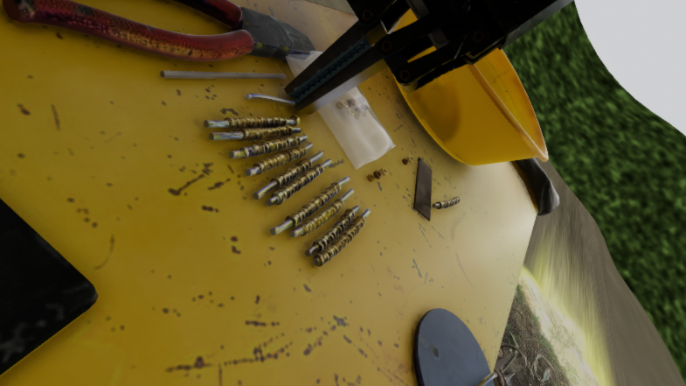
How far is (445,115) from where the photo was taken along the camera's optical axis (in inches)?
16.30

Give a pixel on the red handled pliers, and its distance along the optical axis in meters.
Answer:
(245, 23), 0.263 meters

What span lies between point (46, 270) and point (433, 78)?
22.6cm

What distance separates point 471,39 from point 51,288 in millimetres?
222

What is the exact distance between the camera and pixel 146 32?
0.637 ft

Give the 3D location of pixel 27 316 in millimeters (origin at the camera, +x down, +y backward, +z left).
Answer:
(34, -112, 86)

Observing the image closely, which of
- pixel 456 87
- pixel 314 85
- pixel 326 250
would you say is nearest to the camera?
pixel 326 250

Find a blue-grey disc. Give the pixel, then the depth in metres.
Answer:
(440, 368), 0.238 metres

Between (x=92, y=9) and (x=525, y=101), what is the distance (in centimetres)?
53.1

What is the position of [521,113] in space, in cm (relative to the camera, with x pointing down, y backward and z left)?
(-11.1, -55.5, -25.2)

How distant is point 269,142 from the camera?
8.97 inches

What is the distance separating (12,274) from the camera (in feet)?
0.377

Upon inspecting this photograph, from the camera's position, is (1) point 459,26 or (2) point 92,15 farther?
(1) point 459,26

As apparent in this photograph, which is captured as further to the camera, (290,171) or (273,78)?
(273,78)

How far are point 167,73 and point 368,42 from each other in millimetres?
122

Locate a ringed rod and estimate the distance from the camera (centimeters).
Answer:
[280,160], 22.7 centimeters

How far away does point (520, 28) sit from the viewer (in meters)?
0.225

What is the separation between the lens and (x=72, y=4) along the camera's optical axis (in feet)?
0.565

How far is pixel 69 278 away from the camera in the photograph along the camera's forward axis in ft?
0.406

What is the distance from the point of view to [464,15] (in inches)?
8.88
